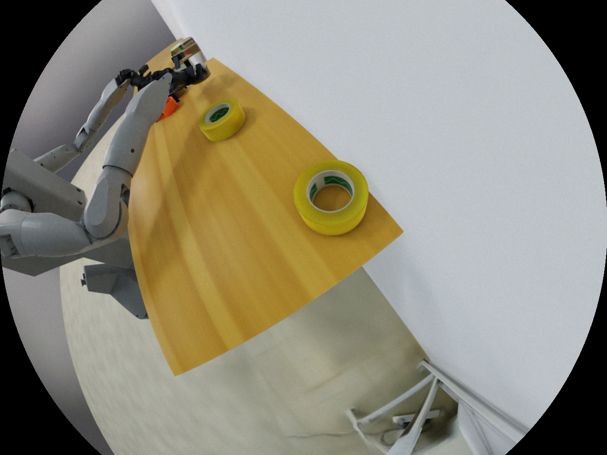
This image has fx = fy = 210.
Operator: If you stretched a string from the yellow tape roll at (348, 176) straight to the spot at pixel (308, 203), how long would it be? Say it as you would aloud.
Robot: eight centimetres
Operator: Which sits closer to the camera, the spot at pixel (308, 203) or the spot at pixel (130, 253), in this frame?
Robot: the spot at pixel (308, 203)
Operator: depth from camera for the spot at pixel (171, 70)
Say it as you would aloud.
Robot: forty-five centimetres
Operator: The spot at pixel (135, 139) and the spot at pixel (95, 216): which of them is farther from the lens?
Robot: the spot at pixel (135, 139)
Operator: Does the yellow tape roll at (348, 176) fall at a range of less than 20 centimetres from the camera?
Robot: no
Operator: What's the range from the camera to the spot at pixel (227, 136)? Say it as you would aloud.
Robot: fifty-one centimetres
